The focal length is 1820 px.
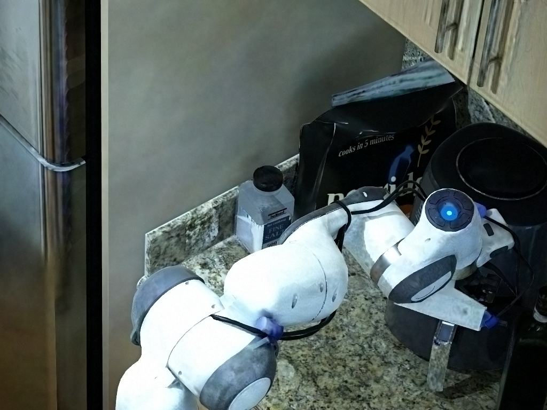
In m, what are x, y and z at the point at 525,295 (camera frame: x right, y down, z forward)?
(0.421, 0.151, 3.043)

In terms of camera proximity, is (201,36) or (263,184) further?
(263,184)

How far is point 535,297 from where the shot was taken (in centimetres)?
306.0

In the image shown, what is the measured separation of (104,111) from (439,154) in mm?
566

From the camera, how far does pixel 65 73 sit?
9.270ft

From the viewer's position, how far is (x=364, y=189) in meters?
2.62

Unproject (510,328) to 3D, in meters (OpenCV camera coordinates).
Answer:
(0.393, 0.204, 3.027)

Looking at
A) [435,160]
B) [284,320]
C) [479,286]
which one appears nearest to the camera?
[284,320]

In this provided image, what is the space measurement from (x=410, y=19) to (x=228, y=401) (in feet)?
2.61

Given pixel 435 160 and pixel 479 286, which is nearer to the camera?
pixel 479 286

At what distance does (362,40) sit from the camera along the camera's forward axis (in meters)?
3.26

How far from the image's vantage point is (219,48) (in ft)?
9.83

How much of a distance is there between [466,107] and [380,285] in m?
0.78

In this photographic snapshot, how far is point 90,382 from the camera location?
3404 mm

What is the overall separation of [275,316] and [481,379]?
886 millimetres

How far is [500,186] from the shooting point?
2972 millimetres

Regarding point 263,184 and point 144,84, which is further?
point 263,184

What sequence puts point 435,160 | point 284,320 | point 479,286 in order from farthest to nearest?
point 435,160 → point 479,286 → point 284,320

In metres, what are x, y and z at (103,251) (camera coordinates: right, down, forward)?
(-0.293, 0.080, 3.147)

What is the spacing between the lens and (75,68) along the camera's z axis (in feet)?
9.28

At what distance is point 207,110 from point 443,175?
413 millimetres

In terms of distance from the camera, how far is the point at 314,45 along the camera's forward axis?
10.405ft

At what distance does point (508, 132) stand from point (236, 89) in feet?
1.53
